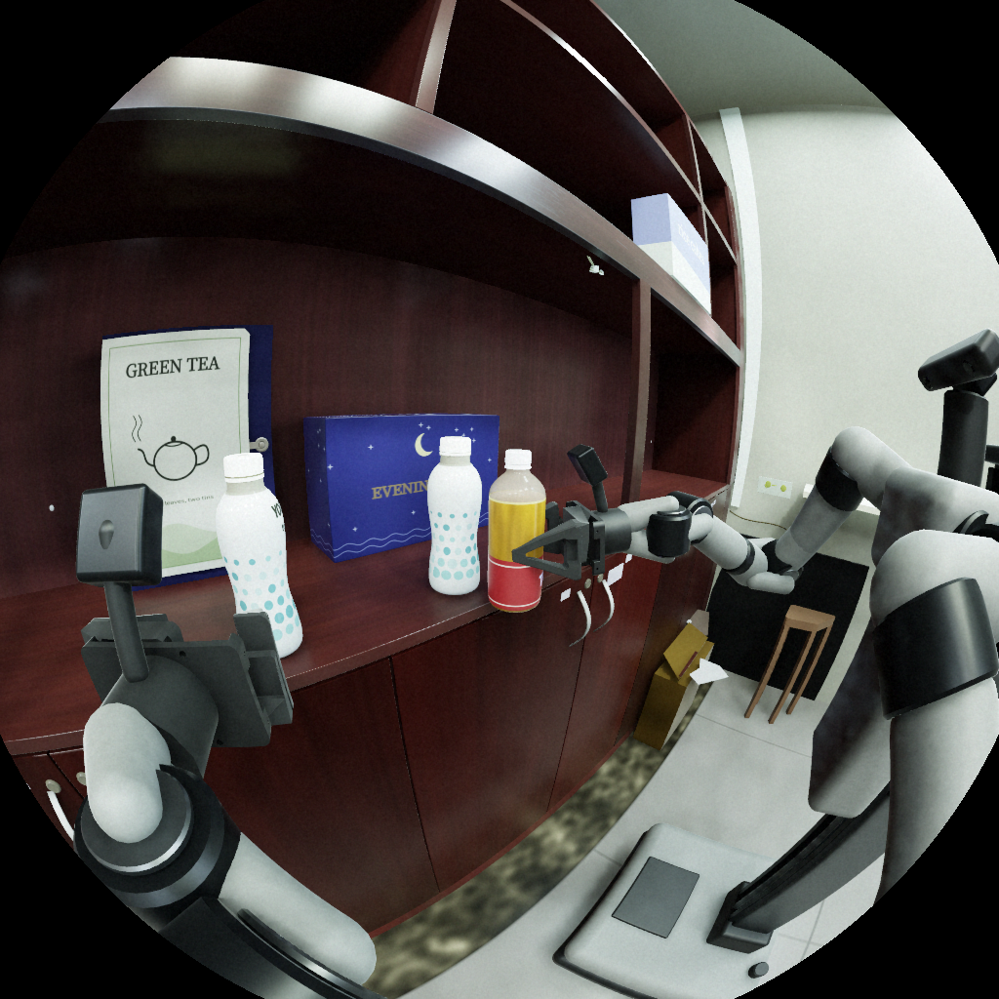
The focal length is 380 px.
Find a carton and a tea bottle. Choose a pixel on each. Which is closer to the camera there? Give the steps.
Carton: pixel (676, 669), depth ≈ 112.6 cm
Tea bottle: pixel (512, 584), depth ≈ 42.3 cm
Comparison: 42.3 < 112.6
Closer to the camera: tea bottle
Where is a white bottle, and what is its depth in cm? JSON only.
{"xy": [247, 565], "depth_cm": 28.8}
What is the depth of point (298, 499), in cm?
64.0
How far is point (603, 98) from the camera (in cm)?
46.6
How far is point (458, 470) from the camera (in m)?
0.458
